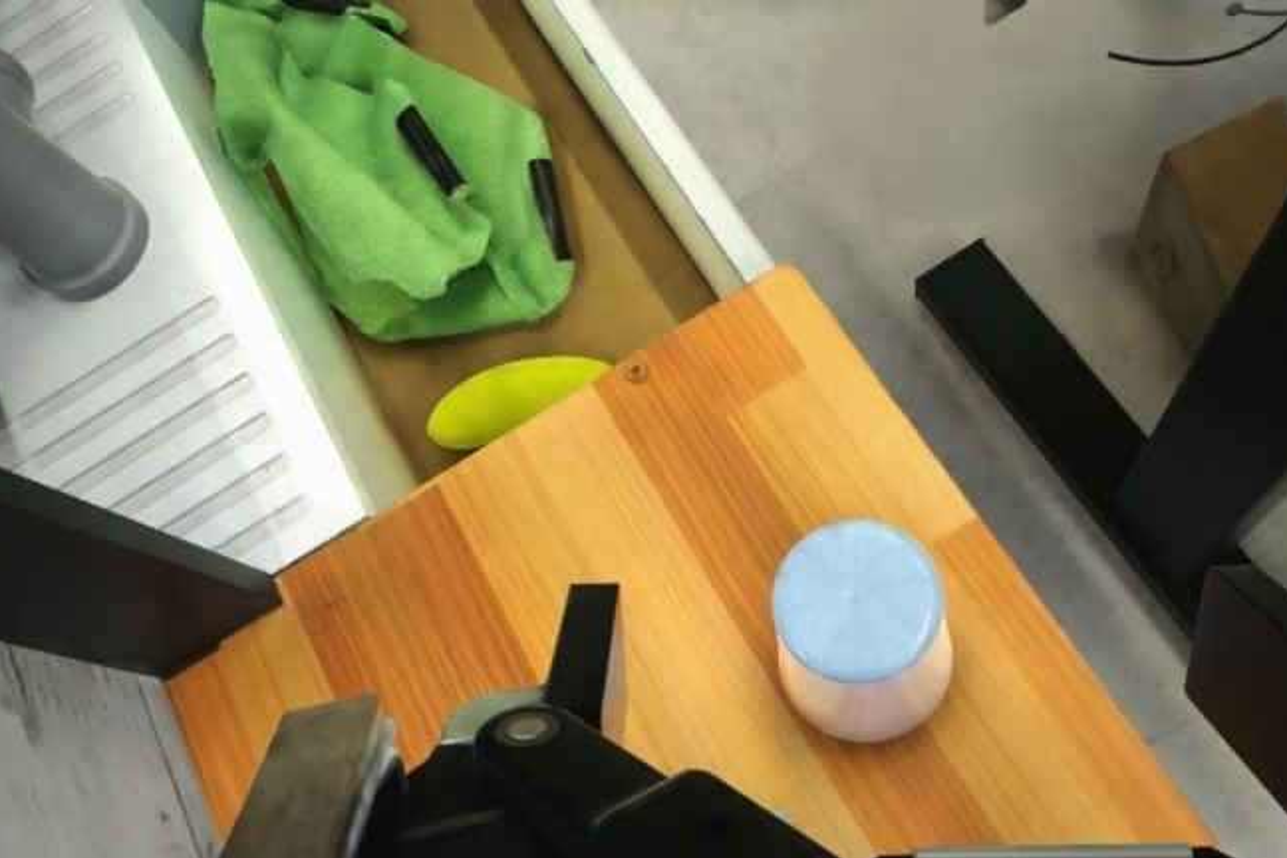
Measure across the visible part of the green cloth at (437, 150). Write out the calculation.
Actual size: about 14.4 cm
Endpoints: (244, 180), (546, 134)
Size in the image = sqrt((546 - 244)^2 + (180 - 134)^2) = 305 px
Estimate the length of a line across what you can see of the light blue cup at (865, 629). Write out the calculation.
Actual size: about 3.7 cm
Endpoints: (778, 642), (945, 618)
Size in the image = sqrt((945 - 778)^2 + (642 - 618)^2) = 169 px
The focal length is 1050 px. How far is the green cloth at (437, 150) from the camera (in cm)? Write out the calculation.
Distance = focal length * actual size / size in the image = 1050 * 14.4 / 305 = 49.6 cm
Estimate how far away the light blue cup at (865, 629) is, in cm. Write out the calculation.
Distance = focal length * actual size / size in the image = 1050 * 3.7 / 169 = 23.0 cm
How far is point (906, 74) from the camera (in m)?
1.016
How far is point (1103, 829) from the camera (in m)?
0.277
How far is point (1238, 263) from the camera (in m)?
0.762
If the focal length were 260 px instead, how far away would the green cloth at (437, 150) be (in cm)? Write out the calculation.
Distance = focal length * actual size / size in the image = 260 * 14.4 / 305 = 12.3 cm
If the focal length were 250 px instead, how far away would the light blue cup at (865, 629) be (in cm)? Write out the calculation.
Distance = focal length * actual size / size in the image = 250 * 3.7 / 169 = 5.5 cm
